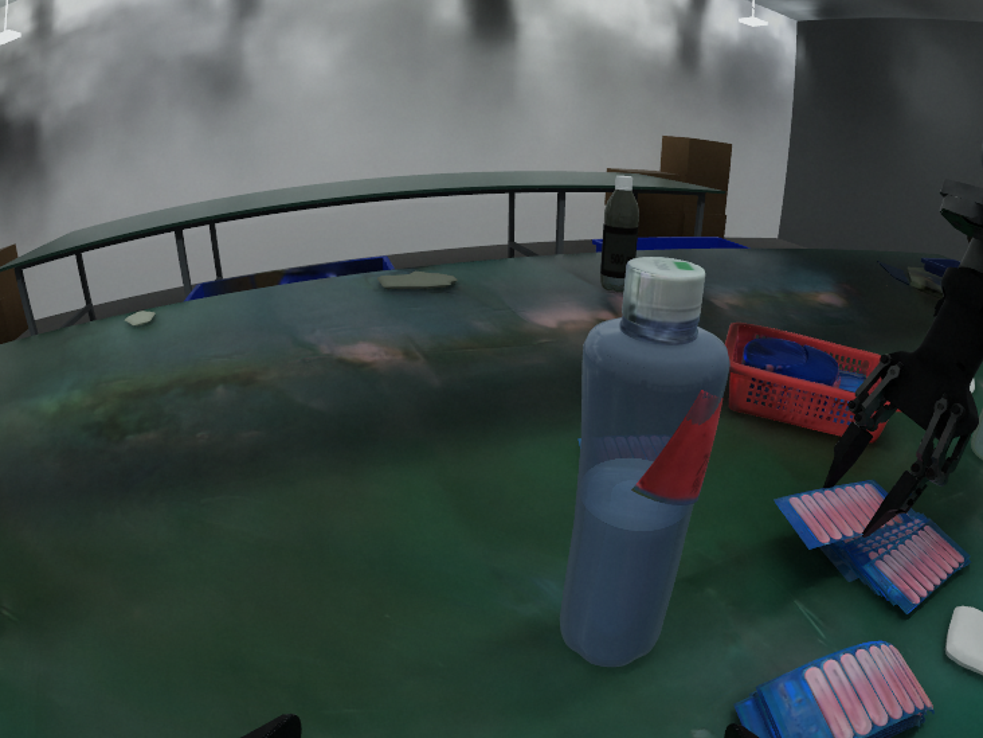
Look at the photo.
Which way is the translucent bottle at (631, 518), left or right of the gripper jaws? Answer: Confirmed: right.
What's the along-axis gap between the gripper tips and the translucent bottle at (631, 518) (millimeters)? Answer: 128 millimeters from the fingertips.
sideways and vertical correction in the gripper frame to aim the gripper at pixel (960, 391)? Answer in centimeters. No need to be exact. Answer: It's 29 centimeters to the right and 6 centimeters up in the gripper's frame.
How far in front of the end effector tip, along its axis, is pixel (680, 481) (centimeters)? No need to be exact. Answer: Approx. 12 centimeters.
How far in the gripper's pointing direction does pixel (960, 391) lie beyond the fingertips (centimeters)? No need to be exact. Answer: Approximately 18 centimeters.
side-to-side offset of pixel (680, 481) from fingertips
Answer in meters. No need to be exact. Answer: My estimate is 0.07 meters to the right.
